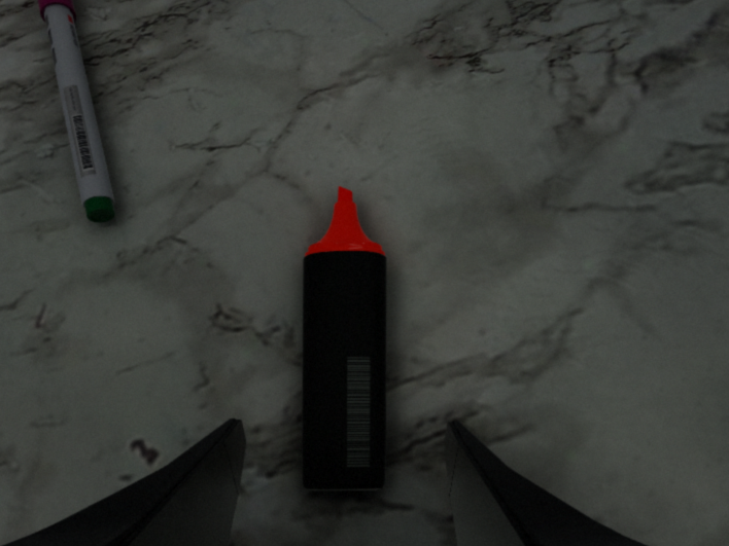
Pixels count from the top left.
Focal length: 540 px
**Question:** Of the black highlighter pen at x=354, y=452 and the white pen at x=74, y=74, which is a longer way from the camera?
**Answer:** That would be the white pen.

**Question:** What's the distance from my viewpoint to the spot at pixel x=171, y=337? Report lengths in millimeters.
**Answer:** Its depth is about 178mm.

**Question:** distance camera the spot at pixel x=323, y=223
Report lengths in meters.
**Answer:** The spot at pixel x=323, y=223 sits about 0.19m away.

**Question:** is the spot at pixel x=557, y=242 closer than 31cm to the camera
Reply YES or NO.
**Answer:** YES

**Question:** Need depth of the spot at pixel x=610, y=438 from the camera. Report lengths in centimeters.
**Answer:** Roughly 16cm.

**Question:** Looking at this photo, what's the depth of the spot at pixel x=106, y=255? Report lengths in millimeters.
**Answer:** I'd estimate 190mm.

